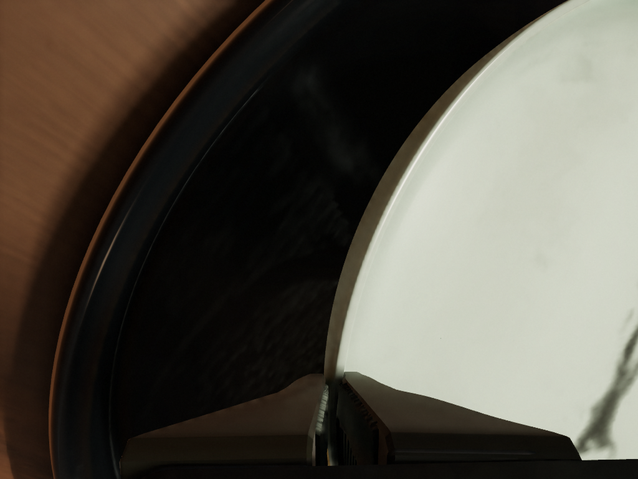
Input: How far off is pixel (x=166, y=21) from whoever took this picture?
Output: approx. 174 mm
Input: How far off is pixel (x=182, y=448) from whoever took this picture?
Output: approx. 75 mm
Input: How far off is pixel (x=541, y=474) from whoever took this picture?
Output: approx. 71 mm
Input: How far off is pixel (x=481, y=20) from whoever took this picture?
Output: approx. 209 mm
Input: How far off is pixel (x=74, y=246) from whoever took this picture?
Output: approx. 195 mm
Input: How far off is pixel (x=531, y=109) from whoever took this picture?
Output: approx. 172 mm
